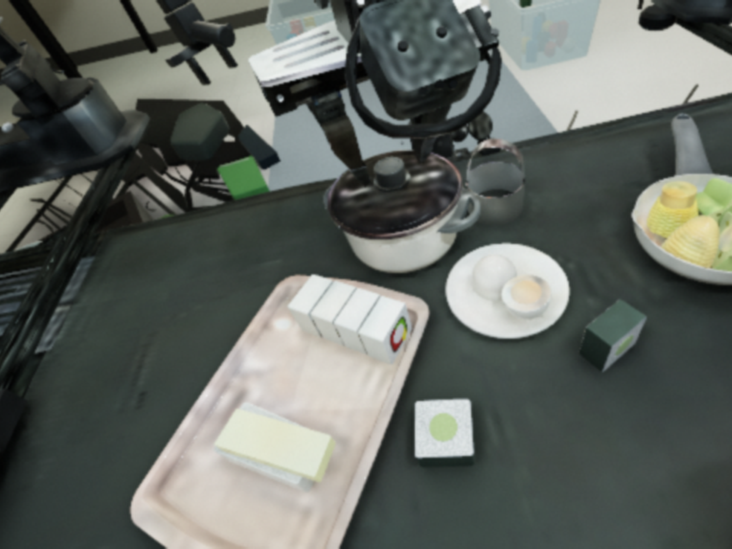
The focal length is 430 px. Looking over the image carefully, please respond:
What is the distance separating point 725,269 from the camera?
0.997 feet

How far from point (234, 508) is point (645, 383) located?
0.955 ft

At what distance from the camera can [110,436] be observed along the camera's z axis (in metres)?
0.36

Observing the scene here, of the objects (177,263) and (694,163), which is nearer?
(694,163)

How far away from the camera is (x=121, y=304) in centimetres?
45.7

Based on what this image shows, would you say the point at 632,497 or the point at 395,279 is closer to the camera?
the point at 632,497

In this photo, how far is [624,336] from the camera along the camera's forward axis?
0.27 metres

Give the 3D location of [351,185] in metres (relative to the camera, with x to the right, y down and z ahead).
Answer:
(-0.011, -0.080, 0.384)

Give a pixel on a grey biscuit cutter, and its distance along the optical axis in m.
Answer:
(500, 215), 0.399 m

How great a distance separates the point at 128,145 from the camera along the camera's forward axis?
63.6 centimetres

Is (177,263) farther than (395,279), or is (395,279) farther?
(177,263)

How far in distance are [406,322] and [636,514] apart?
191 millimetres

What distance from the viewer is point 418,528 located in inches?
10.14

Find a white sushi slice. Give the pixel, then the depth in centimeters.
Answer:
[340, 295], 34.3 centimeters

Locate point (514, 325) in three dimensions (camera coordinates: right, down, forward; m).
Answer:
(0.118, 0.040, 0.324)

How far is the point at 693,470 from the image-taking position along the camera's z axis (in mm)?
237

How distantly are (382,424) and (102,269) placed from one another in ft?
1.25

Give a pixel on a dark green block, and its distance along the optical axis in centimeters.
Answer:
(607, 348), 26.7 centimeters

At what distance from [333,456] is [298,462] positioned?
39 mm

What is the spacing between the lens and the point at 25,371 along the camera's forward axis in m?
0.43

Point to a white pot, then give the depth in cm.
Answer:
(429, 240), 35.7 cm
